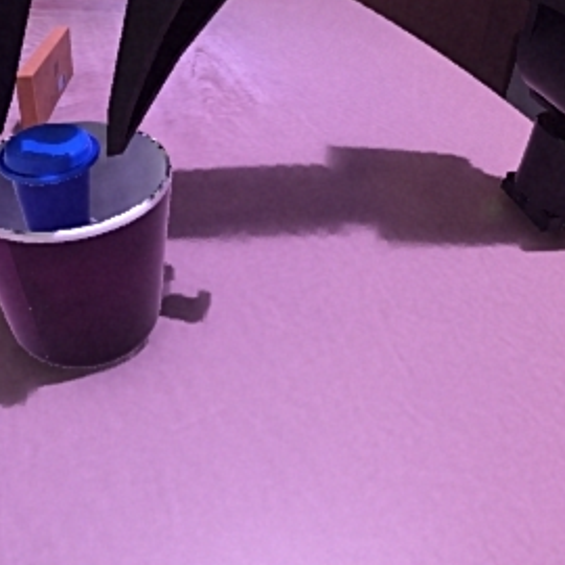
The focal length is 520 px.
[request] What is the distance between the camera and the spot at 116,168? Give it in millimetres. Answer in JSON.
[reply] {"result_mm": 210}
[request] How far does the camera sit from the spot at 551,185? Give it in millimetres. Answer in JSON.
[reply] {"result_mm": 307}
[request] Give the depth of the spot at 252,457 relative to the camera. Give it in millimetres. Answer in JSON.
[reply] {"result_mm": 187}
